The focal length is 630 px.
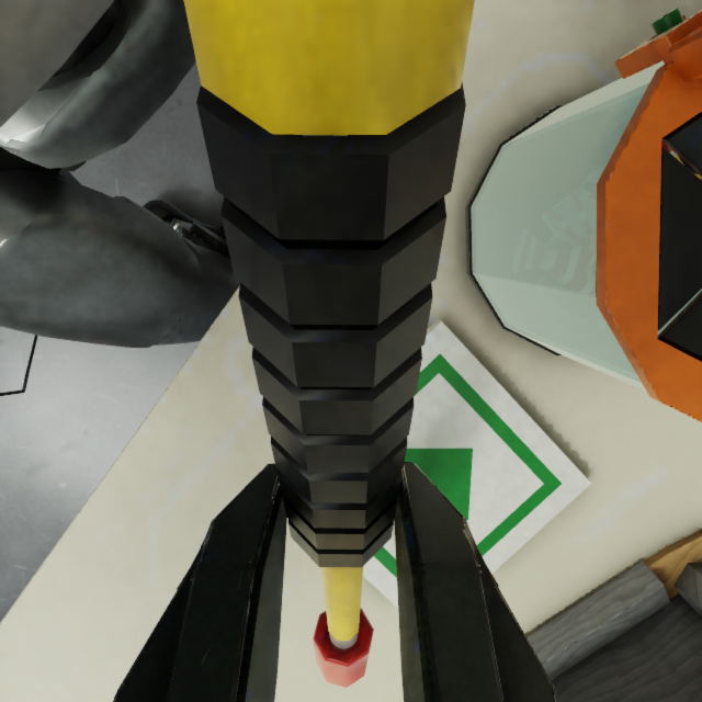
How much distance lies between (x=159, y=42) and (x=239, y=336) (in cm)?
14.1

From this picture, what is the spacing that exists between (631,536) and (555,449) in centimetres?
6.4

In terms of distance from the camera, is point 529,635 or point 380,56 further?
point 529,635

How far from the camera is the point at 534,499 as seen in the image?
0.287 meters

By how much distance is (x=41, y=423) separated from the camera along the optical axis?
1062mm

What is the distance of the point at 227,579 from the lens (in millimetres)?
78

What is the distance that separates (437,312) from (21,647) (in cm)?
24.0

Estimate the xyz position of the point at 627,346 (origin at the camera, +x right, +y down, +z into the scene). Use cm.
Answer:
(6.6, -0.1, 15.2)

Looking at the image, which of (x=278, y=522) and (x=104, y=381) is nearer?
(x=278, y=522)

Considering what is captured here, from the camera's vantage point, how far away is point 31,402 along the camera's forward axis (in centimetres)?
105.4

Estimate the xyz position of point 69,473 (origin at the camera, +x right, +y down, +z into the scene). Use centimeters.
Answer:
(-48.0, 20.9, 108.1)

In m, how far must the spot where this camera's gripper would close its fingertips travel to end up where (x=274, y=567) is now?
0.023

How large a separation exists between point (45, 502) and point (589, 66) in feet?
3.608

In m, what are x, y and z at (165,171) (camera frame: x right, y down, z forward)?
(-0.296, -0.286, 1.008)

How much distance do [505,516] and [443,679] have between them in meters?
0.231

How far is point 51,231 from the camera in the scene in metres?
0.339

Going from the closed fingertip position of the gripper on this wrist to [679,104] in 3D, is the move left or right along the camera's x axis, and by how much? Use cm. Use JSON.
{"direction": "right", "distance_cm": 7.6}

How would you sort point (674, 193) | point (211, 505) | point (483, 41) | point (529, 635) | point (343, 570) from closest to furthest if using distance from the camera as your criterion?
1. point (343, 570)
2. point (674, 193)
3. point (483, 41)
4. point (211, 505)
5. point (529, 635)

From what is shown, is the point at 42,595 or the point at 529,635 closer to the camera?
the point at 42,595

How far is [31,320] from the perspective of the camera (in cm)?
36.8

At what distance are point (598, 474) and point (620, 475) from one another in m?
0.011

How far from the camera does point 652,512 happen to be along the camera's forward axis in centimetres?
30.1

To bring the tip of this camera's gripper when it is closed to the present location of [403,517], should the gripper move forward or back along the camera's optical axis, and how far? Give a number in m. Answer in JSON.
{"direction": "back", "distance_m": 0.017}

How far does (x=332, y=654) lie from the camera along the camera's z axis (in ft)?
0.641

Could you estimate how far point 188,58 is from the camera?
0.325 meters

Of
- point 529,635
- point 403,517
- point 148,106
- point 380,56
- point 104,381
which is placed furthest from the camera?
point 104,381

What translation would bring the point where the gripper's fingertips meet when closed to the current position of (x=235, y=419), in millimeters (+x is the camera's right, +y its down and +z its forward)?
(-49, 9, 166)
